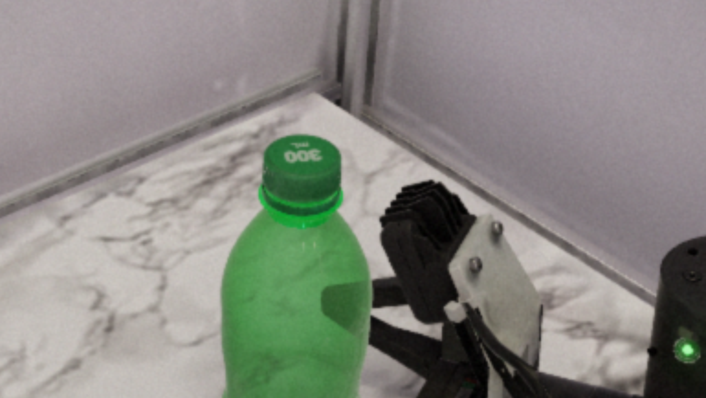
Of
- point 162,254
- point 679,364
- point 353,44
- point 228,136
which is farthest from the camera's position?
point 353,44

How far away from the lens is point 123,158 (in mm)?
804

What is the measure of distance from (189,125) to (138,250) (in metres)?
0.141

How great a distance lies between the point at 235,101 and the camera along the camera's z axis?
0.858 m

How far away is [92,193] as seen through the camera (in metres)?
0.753

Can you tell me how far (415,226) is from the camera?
0.490 m

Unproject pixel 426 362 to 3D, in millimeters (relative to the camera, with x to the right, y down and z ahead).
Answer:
(33, 74, 613)

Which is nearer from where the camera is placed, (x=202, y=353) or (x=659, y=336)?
(x=659, y=336)

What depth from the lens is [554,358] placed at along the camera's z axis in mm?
666

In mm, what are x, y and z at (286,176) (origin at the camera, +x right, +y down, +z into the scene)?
(-25, -8, 498)

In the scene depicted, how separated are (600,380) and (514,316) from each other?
0.528 ft

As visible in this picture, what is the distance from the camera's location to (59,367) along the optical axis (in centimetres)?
63.7

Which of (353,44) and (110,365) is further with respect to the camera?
(353,44)

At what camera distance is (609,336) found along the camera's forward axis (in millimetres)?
681

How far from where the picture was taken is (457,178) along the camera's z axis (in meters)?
0.867

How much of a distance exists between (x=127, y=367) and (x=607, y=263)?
30.3cm

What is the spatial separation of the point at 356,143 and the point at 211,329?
0.615ft
